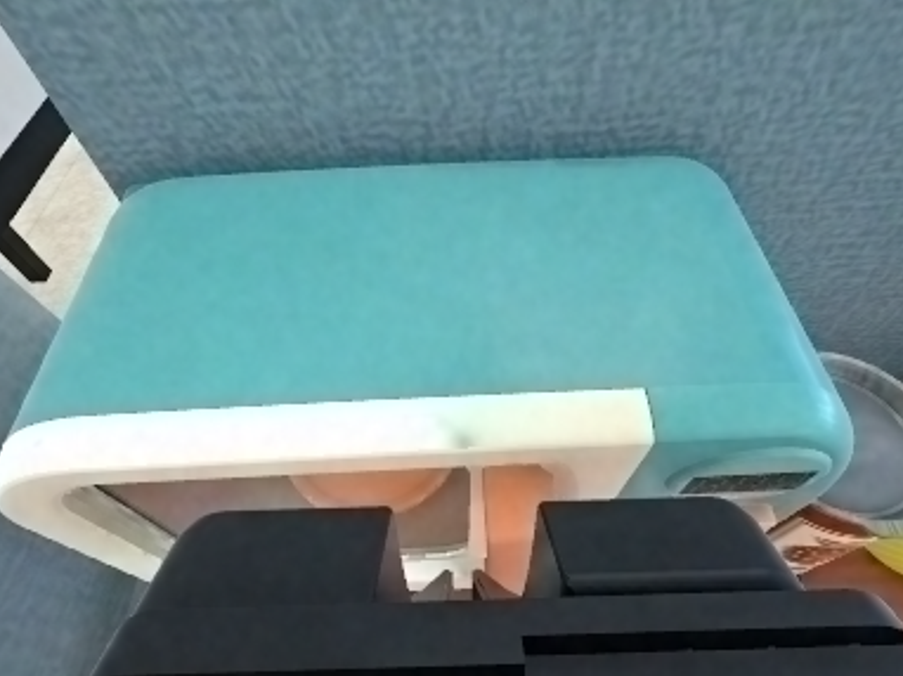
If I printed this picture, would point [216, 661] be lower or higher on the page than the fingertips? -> In the picture, point [216, 661] appears lower than the fingertips.
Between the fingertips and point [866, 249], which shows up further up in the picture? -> Point [866, 249] is further up in the picture.
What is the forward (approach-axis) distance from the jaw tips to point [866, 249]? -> It's 10.7 centimeters.
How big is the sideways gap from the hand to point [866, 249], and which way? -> Should be 16.9 centimeters right.
